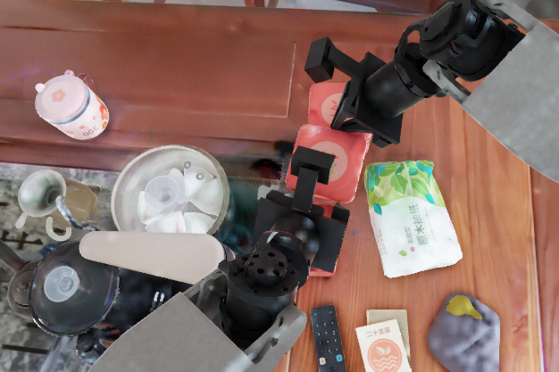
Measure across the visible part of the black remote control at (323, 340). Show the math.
Physical span ≈ 3.7 cm
Endpoints: (314, 342), (340, 337)
Span in pixels = √((340 − 314)² + (342 − 337)²) = 26 px
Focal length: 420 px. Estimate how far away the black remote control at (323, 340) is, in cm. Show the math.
Depth = focal length × physical span / span in pixels = 420 × 3.7 / 26 = 59.8 cm
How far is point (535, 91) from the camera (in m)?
0.345
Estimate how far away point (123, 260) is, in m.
0.469
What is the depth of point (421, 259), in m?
0.546
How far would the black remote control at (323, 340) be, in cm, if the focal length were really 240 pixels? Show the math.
Depth = focal length × physical span / span in pixels = 240 × 3.7 / 26 = 34.2 cm
